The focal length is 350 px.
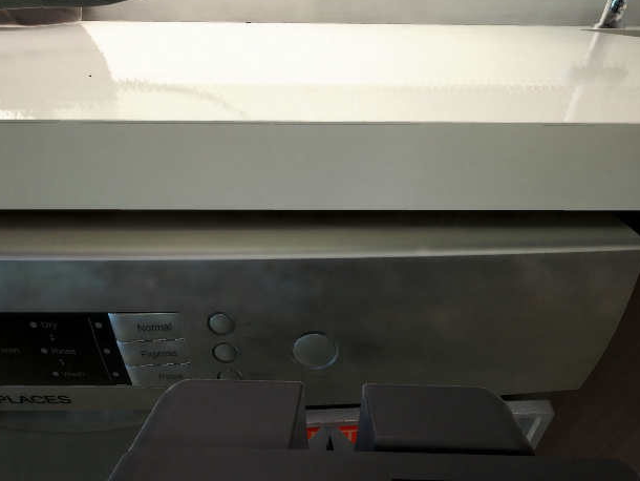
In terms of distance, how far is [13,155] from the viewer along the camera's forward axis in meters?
0.136

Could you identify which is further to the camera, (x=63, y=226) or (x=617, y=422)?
(x=617, y=422)

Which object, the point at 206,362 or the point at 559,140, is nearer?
the point at 559,140

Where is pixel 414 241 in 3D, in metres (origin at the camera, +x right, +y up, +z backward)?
(0.042, 0.000, -0.153)

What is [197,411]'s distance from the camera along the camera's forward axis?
0.046 metres

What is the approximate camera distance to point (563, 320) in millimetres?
164

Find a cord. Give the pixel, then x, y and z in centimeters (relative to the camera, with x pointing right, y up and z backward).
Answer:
(86, 0), at (-19.2, 19.7, -28.9)

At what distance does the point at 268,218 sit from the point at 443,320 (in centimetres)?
9.4

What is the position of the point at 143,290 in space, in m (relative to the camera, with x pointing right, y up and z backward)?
(-0.075, -0.021, -0.151)

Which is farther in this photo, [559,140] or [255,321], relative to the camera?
[255,321]

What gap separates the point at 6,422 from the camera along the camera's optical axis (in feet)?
0.707

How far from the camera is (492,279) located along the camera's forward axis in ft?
0.502

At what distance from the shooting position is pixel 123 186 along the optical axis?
0.143 meters

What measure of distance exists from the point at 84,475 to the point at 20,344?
15.8 centimetres

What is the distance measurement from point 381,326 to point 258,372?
0.211ft

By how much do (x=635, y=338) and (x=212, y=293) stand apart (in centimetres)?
25.1

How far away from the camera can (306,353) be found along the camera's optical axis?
165 millimetres

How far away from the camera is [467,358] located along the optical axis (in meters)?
0.172
